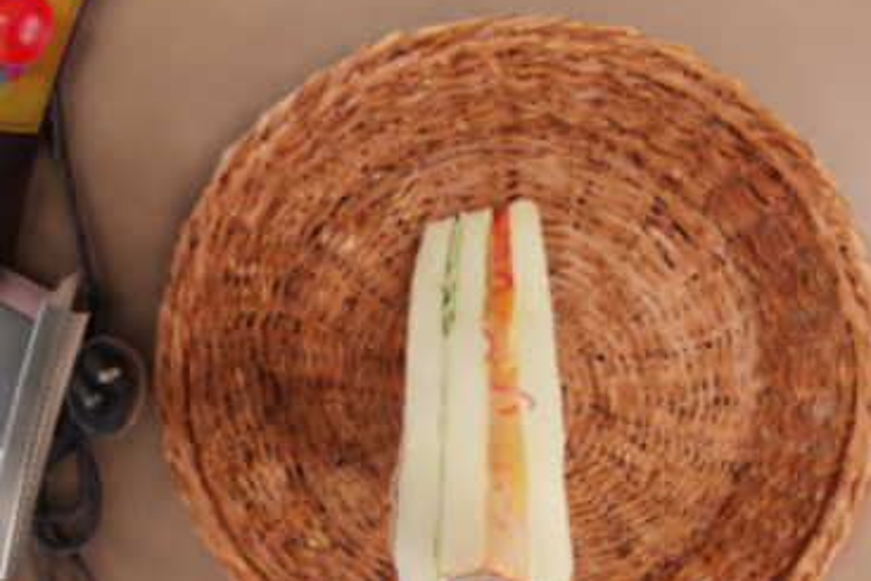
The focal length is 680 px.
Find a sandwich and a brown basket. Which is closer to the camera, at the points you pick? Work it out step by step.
Sandwich: at (480, 430), depth ≈ 20.3 cm
Brown basket: at (554, 46), depth ≈ 22.5 cm
Depths: 20.3 < 22.5
Closer to the camera: sandwich
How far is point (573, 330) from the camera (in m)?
0.271
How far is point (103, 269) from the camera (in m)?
0.296
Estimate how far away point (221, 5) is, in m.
0.281
